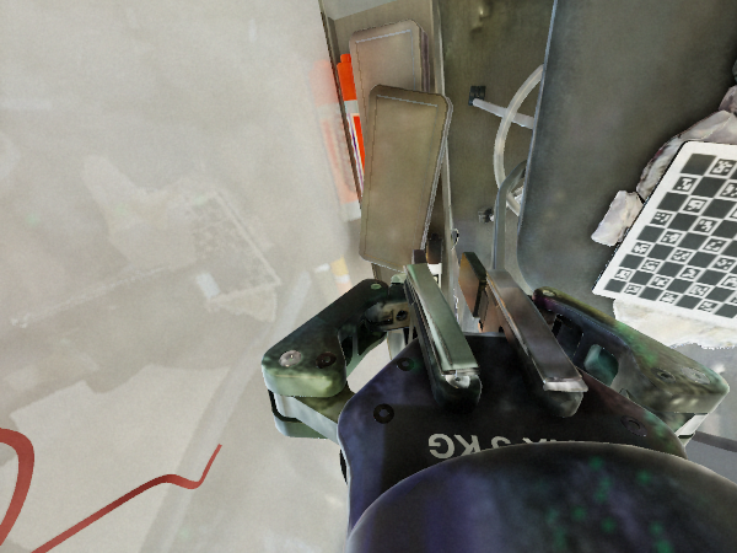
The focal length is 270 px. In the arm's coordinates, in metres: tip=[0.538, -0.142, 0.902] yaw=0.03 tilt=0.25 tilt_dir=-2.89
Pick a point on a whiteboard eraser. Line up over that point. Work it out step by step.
Whiteboard eraser: at (404, 119)
Where the gripper would land: (470, 141)
Error right in the picture ≈ -0.038 m
Error up in the picture ≈ 0.078 m
Picture right, in the arm's axes = (cos(yaw), sin(yaw)) = (cos(0.03), sin(0.03)) = (1.000, 0.030)
Picture up, in the arm's axes = (-sin(yaw), cos(yaw)) = (-0.030, 1.000)
Move = error right × picture right + error up × picture up = -0.038 × (1.000, 0.030) + 0.078 × (-0.030, 1.000) = (-0.040, 0.077) m
Goal = tip + move = (0.538, -0.142) + (-0.040, 0.077) = (0.498, -0.065) m
Length of the move = √((-0.040)² + 0.077²) = 0.087 m
Lined up before the move (within 0.02 m)? 0.087 ≥ 0.02, so no
